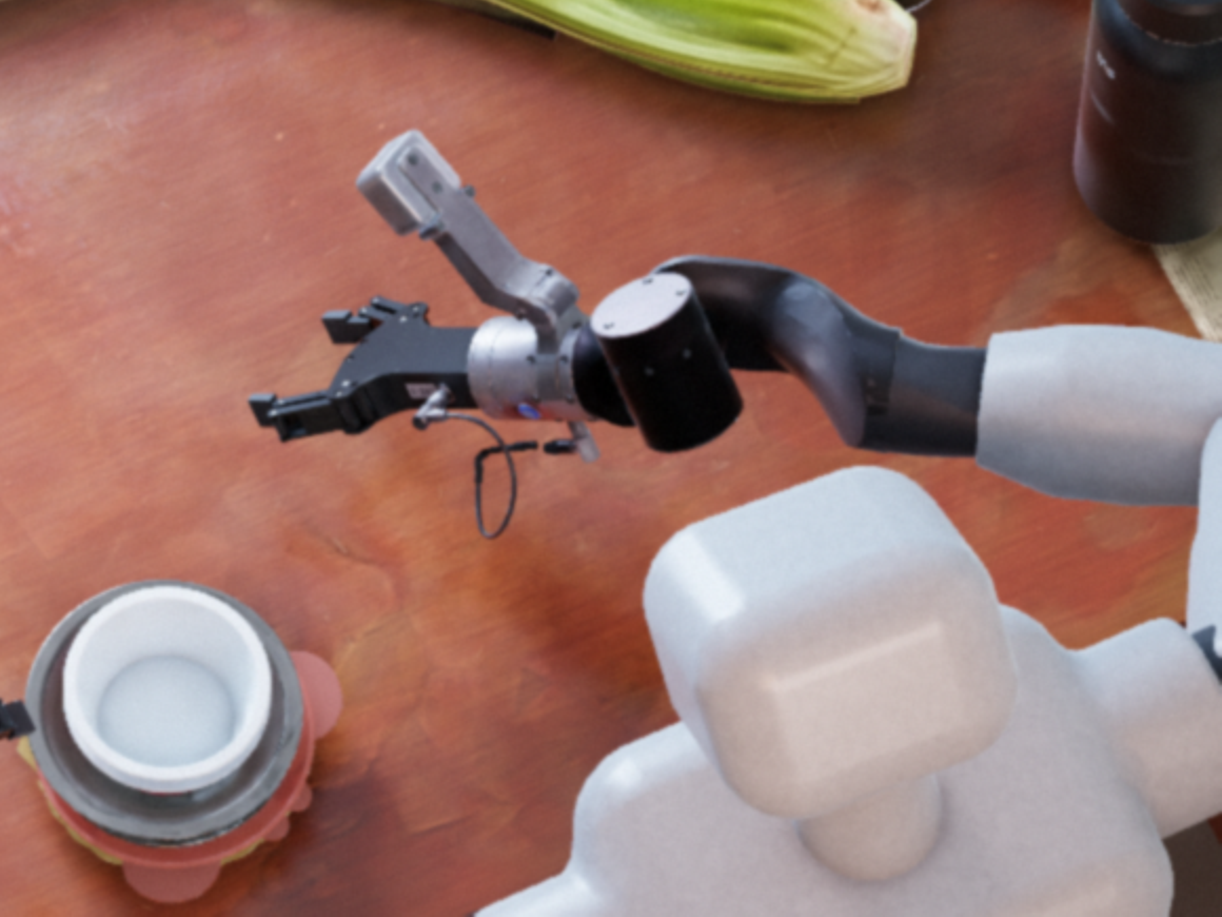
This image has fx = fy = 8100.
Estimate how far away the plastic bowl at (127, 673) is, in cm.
449.6
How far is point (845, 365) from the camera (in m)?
4.282
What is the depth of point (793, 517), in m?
3.805
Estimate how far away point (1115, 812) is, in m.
3.904
